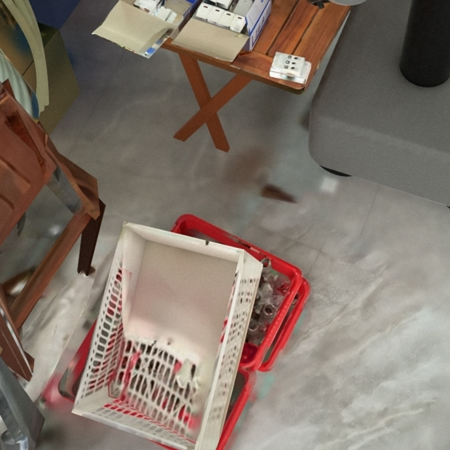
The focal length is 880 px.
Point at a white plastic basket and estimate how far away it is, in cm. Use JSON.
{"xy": [192, 323], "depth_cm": 194.5}
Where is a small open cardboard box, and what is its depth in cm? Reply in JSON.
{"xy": [196, 32], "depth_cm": 172.2}
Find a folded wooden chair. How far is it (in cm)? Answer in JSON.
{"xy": [32, 145], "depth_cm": 162.1}
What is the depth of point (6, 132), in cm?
154.1
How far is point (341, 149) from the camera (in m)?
2.148
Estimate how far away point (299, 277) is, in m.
2.022
